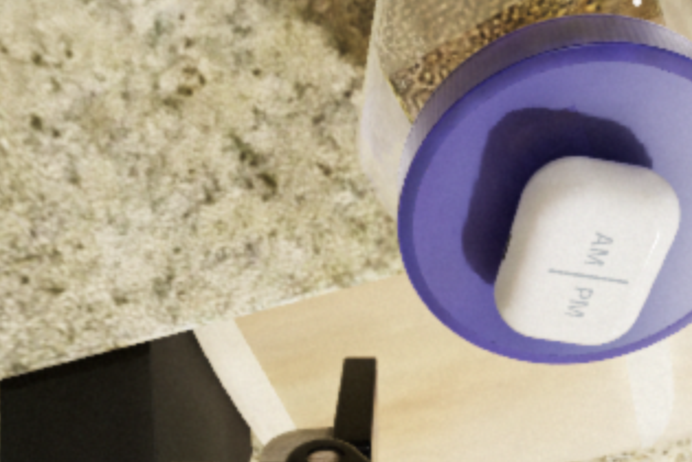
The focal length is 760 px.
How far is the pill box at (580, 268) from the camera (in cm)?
22.8
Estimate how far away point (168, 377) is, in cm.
55.3
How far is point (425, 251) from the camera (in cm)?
23.7
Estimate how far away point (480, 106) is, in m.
0.208
